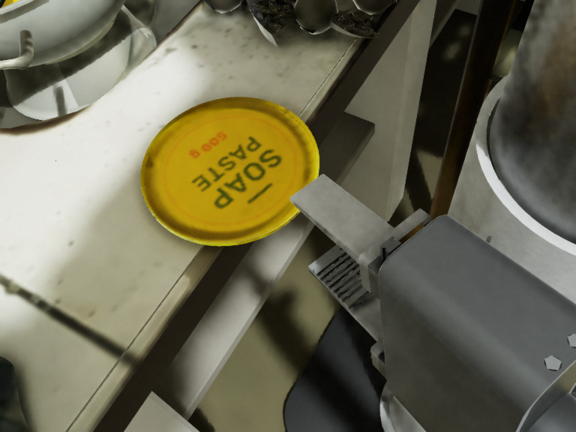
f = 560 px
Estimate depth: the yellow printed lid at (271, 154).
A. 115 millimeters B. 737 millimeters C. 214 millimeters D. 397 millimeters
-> D
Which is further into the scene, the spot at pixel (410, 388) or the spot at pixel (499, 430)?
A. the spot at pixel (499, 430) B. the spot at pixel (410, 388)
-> B
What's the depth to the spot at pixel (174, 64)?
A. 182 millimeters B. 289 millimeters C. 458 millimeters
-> C
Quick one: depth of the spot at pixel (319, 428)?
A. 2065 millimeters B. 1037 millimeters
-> B
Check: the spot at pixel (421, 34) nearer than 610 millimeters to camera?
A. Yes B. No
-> B
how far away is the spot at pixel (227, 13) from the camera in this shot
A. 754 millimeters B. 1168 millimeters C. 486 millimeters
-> C
